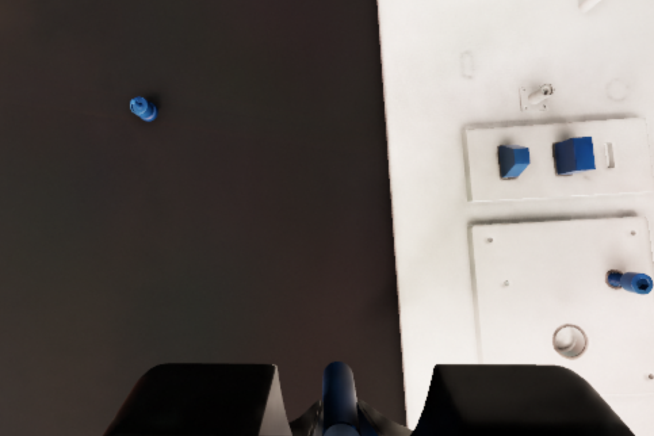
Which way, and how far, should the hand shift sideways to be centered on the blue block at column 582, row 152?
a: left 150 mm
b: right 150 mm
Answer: b
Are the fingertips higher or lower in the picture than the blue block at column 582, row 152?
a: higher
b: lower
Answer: b
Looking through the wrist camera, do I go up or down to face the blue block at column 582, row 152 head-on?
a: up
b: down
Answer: a
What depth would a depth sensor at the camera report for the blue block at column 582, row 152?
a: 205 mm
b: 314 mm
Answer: a
